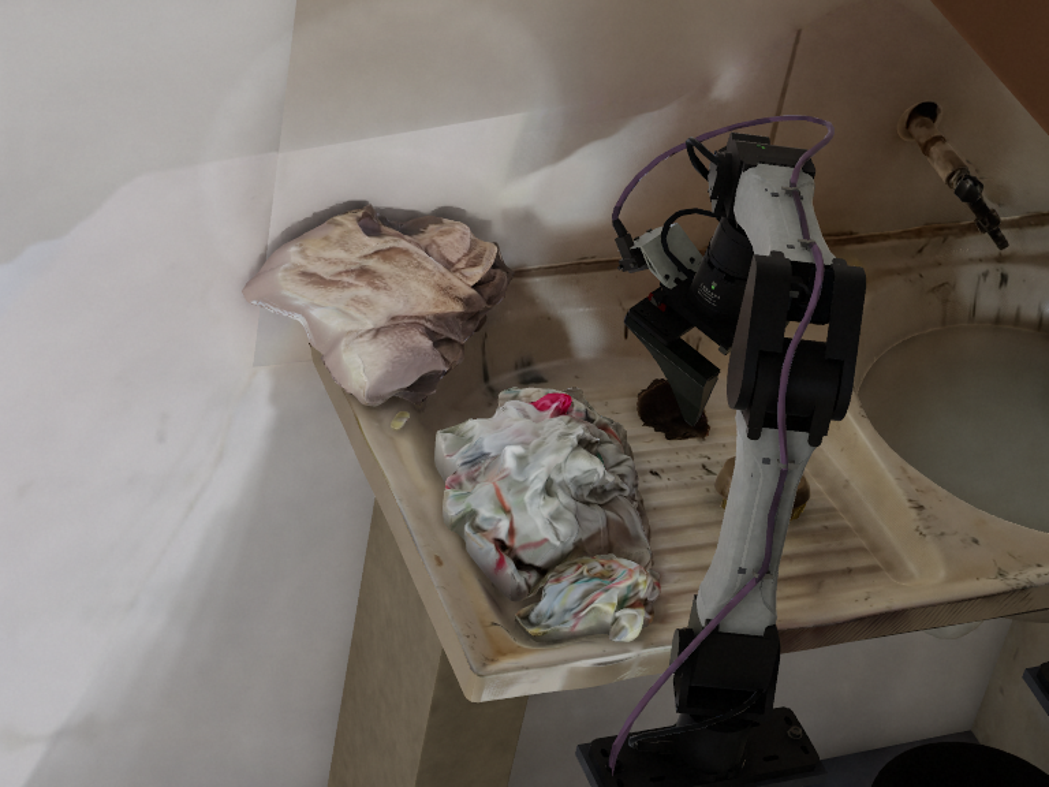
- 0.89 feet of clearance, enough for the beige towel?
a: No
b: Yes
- b: Yes
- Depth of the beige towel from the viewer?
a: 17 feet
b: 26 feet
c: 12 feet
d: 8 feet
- d: 8 feet
